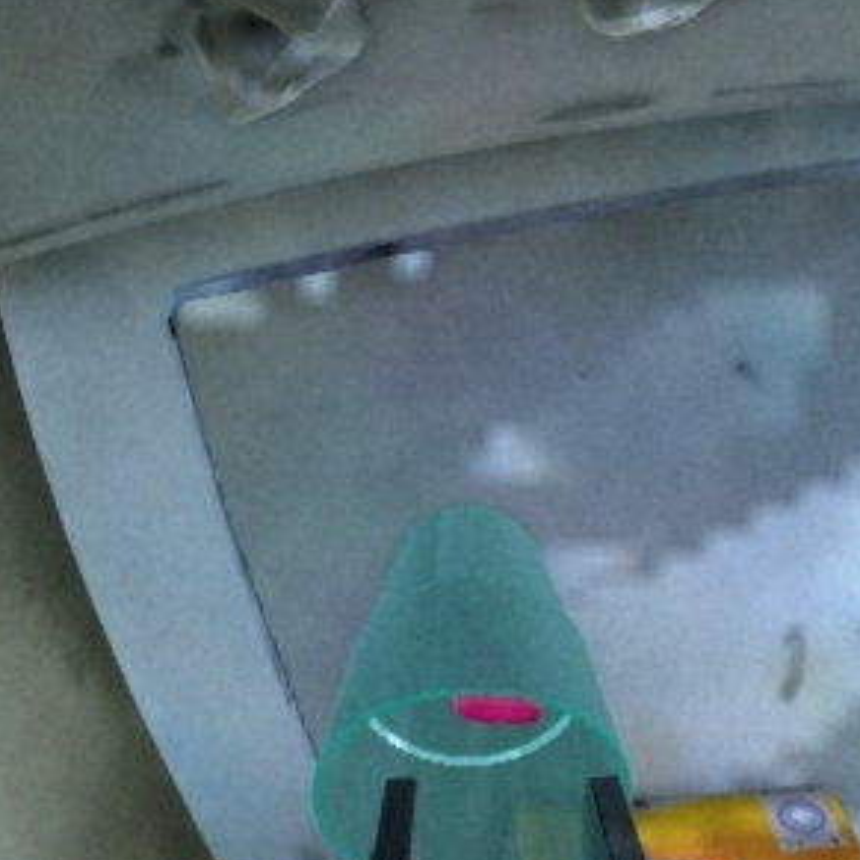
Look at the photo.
What left/right and up/down correction puts point x=565, y=441 dead ahead of the jaws?
right: 3 centimetres, up: 5 centimetres
how much left or right till im lined up with point x=669, y=69
right: 6 centimetres
From the camera's perspective on the wrist, up or down to point at point x=669, y=69?
up
In the direction the gripper is pointing, how far off is point x=669, y=69?
9 centimetres
